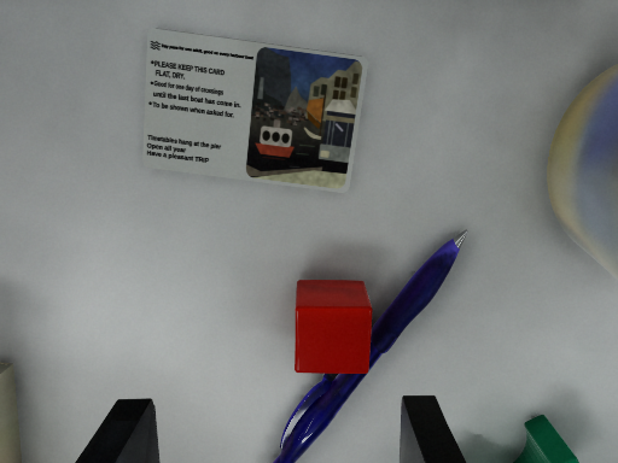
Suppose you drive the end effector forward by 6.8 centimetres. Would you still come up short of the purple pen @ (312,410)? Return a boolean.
true
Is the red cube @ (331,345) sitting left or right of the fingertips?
right
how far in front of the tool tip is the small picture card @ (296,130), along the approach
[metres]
0.101 metres
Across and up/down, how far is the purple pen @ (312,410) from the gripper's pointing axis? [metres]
right 0.008 metres, down 0.064 metres
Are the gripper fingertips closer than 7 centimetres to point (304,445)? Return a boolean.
false
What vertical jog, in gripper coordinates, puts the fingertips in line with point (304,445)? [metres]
down 0.079 metres
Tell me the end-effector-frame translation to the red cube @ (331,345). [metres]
right 0.015 metres, down 0.019 metres, forward 0.075 metres
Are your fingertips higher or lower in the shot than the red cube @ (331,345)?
lower
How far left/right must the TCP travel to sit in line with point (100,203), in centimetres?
left 8.2 centimetres
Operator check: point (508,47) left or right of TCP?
right
